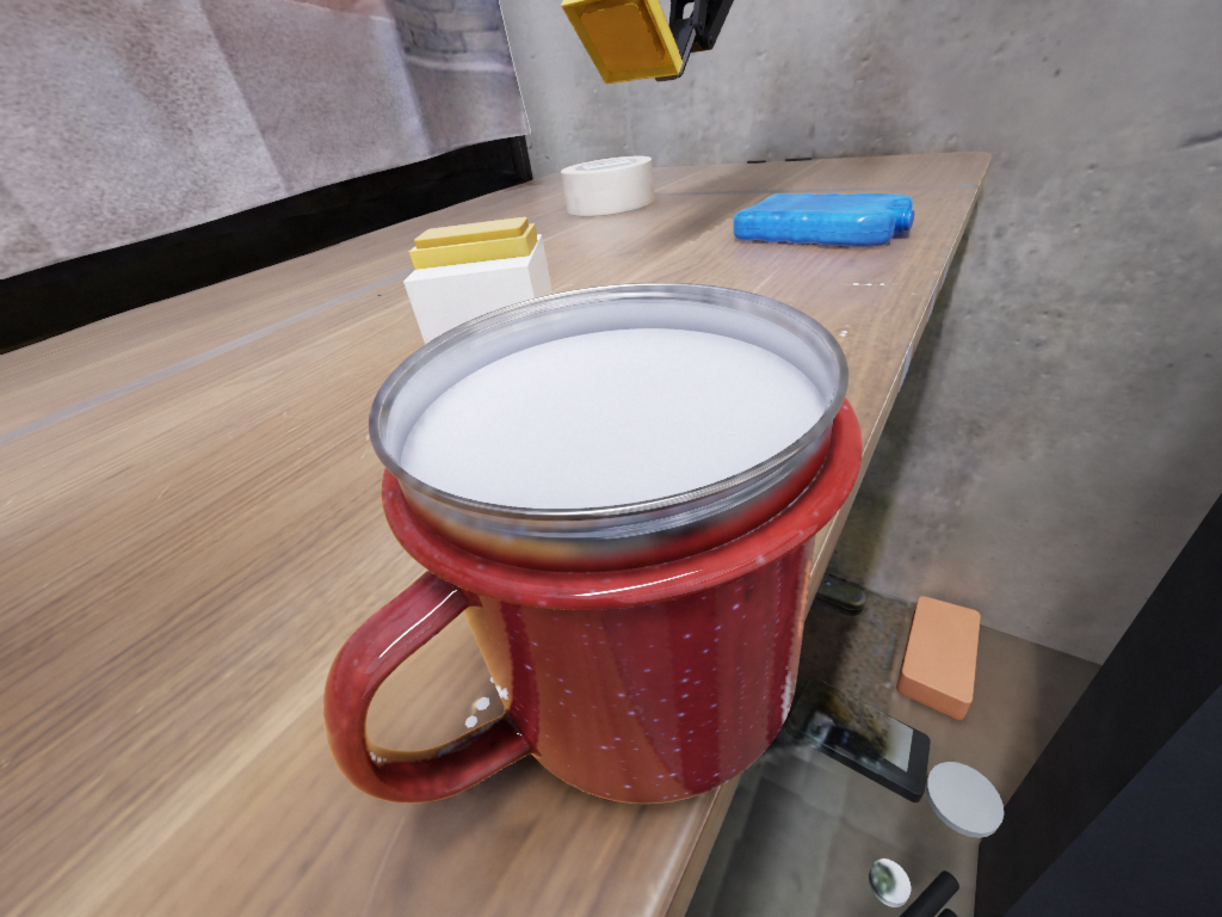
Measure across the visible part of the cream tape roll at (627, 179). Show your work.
Actual size ≈ 11.2 cm
Opposite edges: (564, 192), (652, 180)
Size in the image = sqrt((652 - 564)^2 + (192 - 180)^2) = 89 px
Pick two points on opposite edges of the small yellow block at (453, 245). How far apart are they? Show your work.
Actual size ≈ 6.9 cm
Opposite edges: (409, 251), (536, 235)
Size in the image = sqrt((536 - 409)^2 + (251 - 235)^2) = 128 px
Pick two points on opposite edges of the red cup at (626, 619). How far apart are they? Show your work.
Actual size ≈ 8.4 cm
Opposite edges: (330, 665), (807, 591)
Size in the image = sqrt((807 - 330)^2 + (665 - 591)^2) = 483 px
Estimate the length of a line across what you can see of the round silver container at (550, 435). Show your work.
Actual size ≈ 7.7 cm
Opposite edges: (377, 457), (844, 398)
Size in the image = sqrt((844 - 377)^2 + (457 - 398)^2) = 471 px
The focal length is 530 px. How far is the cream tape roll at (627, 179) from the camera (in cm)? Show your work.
Depth = focal length * actual size / size in the image = 530 * 11.2 / 89 = 66.7 cm
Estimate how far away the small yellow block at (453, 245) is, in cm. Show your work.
Depth = focal length * actual size / size in the image = 530 * 6.9 / 128 = 28.6 cm
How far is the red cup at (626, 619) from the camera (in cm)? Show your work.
Depth = focal length * actual size / size in the image = 530 * 8.4 / 483 = 9.2 cm
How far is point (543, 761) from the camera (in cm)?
12.5
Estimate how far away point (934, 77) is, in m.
0.693
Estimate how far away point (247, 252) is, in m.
0.657
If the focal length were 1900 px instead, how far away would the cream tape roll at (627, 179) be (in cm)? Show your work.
Depth = focal length * actual size / size in the image = 1900 * 11.2 / 89 = 239.1 cm
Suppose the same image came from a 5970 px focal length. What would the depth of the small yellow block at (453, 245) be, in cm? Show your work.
Depth = focal length * actual size / size in the image = 5970 * 6.9 / 128 = 321.8 cm
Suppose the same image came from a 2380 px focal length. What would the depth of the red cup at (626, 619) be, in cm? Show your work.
Depth = focal length * actual size / size in the image = 2380 * 8.4 / 483 = 41.4 cm
